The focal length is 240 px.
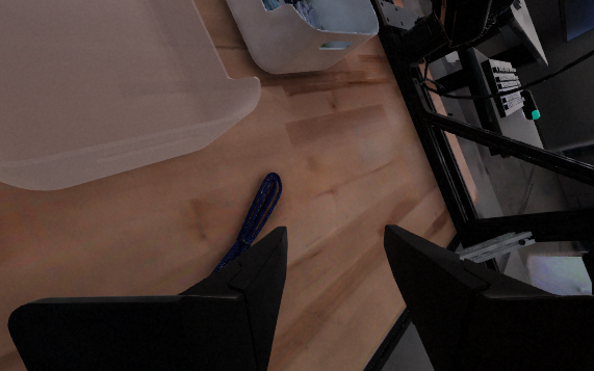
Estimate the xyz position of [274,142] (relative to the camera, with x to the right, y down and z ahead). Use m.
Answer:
(-0.024, -0.044, 0.249)

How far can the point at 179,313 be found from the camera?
36mm

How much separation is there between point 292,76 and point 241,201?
6.61 inches

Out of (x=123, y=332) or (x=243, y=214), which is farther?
(x=243, y=214)

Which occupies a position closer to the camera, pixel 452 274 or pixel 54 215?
pixel 452 274

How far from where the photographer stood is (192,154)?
199 mm

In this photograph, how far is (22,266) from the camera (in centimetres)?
13.4

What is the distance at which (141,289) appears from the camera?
16.1cm

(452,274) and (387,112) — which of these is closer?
(452,274)

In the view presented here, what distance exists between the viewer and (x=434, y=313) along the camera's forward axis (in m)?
0.069

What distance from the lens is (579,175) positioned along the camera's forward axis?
31.5cm

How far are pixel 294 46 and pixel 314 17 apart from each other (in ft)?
0.260

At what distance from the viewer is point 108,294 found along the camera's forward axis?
0.151 metres

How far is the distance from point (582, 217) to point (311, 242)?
1.250 ft

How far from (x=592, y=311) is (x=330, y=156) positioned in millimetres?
267

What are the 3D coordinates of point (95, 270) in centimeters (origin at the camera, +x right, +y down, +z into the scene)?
(-12.4, 5.2, 15.0)

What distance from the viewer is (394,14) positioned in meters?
0.446
